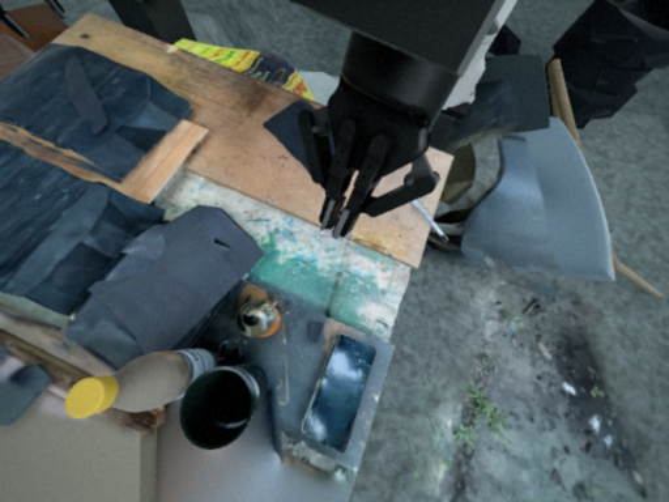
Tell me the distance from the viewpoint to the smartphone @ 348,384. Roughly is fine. About 39 centimeters.
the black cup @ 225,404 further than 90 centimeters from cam No.
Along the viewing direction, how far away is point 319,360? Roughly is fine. About 42 centimeters.
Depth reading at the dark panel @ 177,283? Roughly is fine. About 42 centimeters.
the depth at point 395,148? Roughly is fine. About 17 centimeters.
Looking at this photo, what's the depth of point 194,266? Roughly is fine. About 44 centimeters.
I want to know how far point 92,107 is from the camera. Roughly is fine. About 49 centimeters.
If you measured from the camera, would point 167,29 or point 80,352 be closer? Point 80,352.
